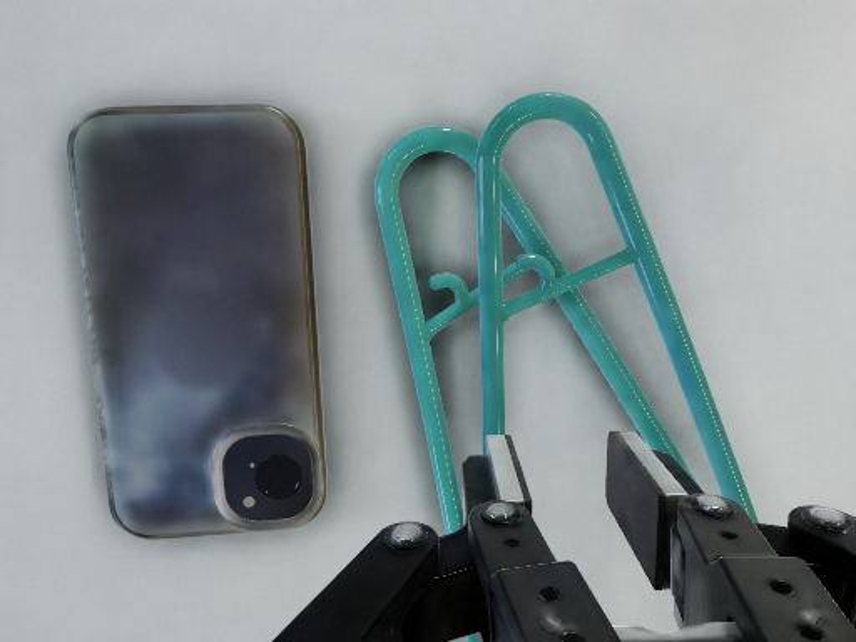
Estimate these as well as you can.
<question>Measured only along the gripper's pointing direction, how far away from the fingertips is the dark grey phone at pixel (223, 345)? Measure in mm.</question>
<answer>About 57 mm.</answer>
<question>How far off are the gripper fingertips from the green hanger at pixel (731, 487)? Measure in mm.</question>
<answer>About 96 mm.</answer>
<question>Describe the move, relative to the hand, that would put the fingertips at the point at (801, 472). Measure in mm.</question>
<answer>122 mm right, 44 mm down and 84 mm forward.</answer>
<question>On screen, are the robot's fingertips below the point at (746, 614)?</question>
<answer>No.</answer>
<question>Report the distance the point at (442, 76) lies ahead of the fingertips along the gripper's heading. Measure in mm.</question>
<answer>About 82 mm.</answer>
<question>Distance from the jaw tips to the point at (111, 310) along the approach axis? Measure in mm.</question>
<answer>About 54 mm.</answer>
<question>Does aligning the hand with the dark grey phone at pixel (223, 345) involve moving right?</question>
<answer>No.</answer>
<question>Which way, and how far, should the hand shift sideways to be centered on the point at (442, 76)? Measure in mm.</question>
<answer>29 mm left.</answer>
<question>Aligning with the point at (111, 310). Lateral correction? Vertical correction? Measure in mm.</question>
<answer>143 mm left and 31 mm up.</answer>
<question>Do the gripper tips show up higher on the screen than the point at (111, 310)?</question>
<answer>No.</answer>
